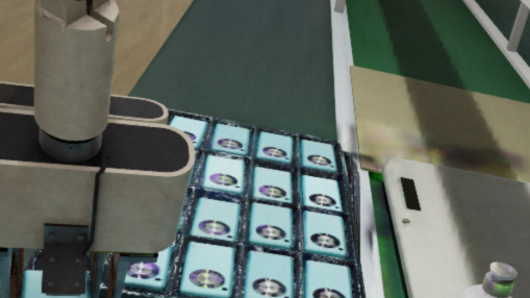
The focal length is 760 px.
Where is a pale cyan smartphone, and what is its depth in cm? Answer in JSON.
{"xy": [210, 270], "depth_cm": 86.5}
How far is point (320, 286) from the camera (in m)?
0.889
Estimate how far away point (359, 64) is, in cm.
205.8
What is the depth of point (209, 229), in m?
0.943
